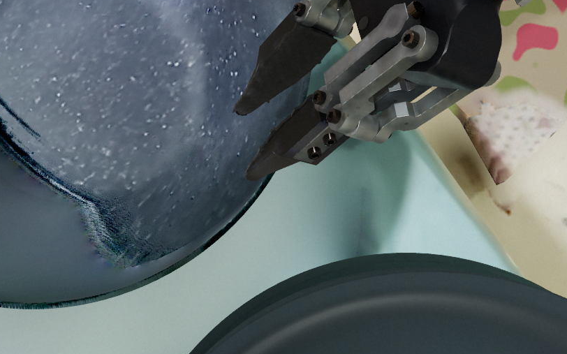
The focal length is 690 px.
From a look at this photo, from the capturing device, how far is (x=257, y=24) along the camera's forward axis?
1.557ft

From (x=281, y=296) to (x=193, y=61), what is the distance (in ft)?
0.663

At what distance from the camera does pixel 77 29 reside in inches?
19.91

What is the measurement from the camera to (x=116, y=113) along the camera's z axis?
0.497 metres

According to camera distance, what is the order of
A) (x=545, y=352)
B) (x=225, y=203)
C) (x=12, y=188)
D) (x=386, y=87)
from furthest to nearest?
(x=12, y=188) > (x=225, y=203) > (x=545, y=352) > (x=386, y=87)

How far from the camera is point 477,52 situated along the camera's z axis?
0.220m

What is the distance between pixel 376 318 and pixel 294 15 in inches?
7.06

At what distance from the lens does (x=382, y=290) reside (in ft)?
1.088

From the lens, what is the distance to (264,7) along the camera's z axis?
18.46 inches

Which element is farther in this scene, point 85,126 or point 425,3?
point 85,126

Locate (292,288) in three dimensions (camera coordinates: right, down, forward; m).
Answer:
(0.005, 0.063, 0.390)

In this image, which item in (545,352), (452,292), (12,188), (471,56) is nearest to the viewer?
(471,56)

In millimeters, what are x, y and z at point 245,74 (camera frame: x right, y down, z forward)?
(-27, -71, 480)

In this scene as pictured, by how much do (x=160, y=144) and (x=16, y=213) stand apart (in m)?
0.110

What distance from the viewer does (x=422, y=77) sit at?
23.3cm

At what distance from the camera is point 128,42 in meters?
0.505

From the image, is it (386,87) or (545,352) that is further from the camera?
(545,352)

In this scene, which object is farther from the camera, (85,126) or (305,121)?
(85,126)

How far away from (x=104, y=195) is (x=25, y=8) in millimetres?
154

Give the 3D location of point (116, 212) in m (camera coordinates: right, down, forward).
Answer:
(-0.116, 0.025, 0.476)

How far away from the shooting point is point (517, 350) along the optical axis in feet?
1.266

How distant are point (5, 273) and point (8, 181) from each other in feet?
0.278

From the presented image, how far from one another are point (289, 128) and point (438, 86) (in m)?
0.063
